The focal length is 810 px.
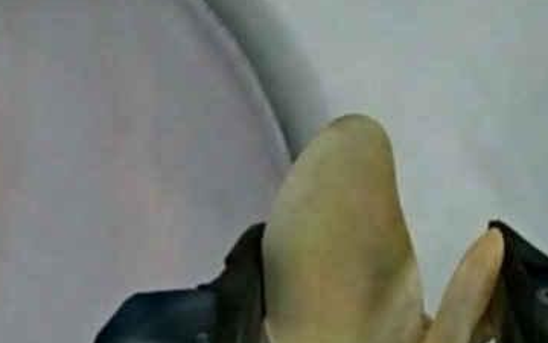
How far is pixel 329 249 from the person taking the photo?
18.8 centimetres

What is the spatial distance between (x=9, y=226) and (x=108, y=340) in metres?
0.174

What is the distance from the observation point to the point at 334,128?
0.641 feet

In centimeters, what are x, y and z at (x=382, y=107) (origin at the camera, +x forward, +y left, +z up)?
(29.1, -4.0, 2.3)

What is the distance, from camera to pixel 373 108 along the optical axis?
11.47 inches

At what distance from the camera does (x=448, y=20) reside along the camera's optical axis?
0.903ft

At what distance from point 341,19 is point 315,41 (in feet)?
0.040

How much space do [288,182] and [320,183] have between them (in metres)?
0.010

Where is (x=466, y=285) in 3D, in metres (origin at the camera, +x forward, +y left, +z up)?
(0.166, -0.040, -0.024)

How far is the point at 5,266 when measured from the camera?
33.1 cm

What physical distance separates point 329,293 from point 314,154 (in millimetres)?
33

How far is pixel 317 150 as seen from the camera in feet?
0.637

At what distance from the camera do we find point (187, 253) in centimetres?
31.9

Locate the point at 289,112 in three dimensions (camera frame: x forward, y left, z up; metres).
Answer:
(0.296, -0.006, 0.022)

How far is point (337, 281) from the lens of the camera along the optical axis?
0.189 meters

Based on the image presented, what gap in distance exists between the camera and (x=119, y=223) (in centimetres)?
31.7
